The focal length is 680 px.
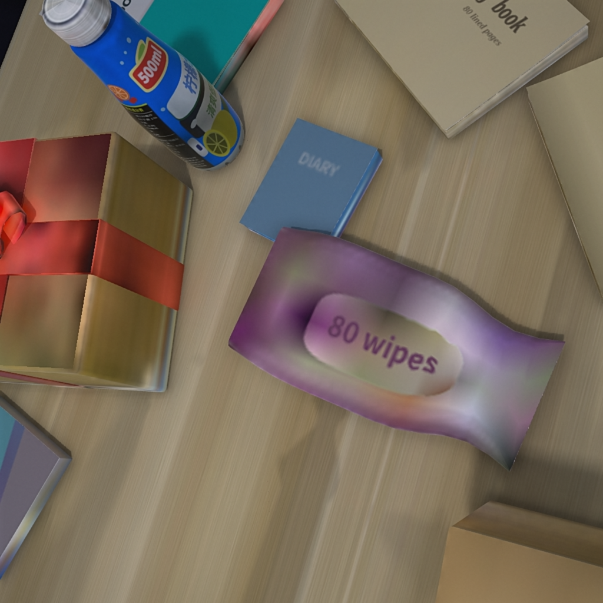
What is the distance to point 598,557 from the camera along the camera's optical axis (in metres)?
0.33

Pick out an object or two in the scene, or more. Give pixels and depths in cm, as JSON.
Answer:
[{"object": "blue notebook", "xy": [322, 177], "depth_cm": 56.9}, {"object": "purple packet", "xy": [428, 370], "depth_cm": 46.1}, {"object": "blue bottle", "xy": [159, 106], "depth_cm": 53.1}]

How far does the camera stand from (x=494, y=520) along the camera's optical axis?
1.273 feet

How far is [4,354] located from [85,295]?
3.18 inches

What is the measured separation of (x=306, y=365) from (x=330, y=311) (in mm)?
43

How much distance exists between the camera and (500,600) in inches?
12.65

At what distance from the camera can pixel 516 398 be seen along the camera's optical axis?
0.45m

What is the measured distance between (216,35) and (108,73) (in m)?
0.19

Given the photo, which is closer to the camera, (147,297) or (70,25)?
(70,25)

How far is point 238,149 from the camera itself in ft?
2.05

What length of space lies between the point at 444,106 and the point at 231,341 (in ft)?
0.83

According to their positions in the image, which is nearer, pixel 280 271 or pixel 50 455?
pixel 280 271

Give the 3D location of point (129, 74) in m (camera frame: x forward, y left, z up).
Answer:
(0.497, 0.125, 0.166)

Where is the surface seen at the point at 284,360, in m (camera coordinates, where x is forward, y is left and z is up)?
(0.499, 0.013, -0.043)

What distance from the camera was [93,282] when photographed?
50.5cm

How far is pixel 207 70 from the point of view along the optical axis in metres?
0.64

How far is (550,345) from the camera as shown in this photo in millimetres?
457
